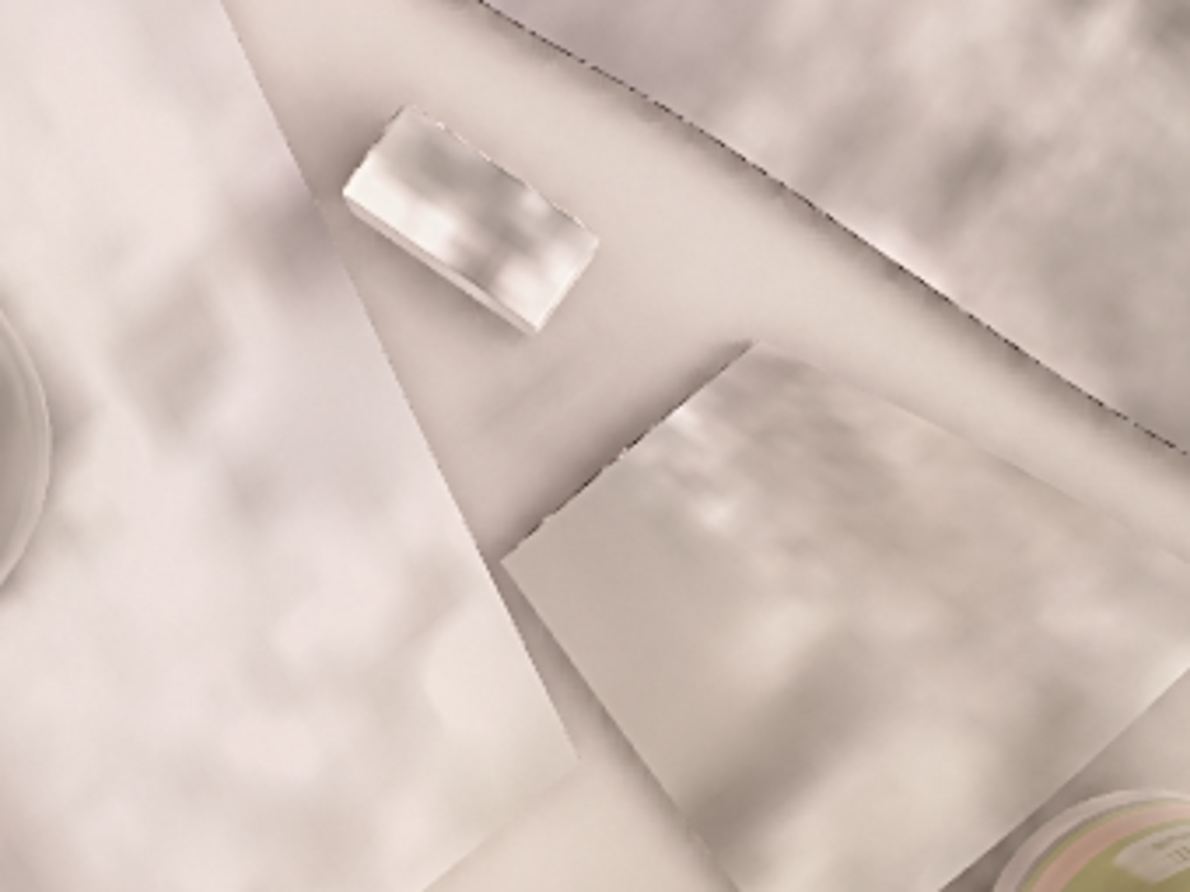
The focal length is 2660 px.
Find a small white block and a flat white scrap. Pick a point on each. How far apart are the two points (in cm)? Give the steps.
Small white block: at (512, 257), depth ~ 49.9 cm
Flat white scrap: at (719, 617), depth ~ 50.7 cm
Offset across the image ~ 7.8 cm
Depth offset = 50.7 - 49.9 = 0.8 cm
Total distance = sqrt(offset across the image**2 + depth offset**2) = sqrt(7.8**2 + 0.8**2) = 7.8 cm
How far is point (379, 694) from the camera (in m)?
0.521
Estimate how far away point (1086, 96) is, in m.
0.530
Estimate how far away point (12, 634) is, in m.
0.513
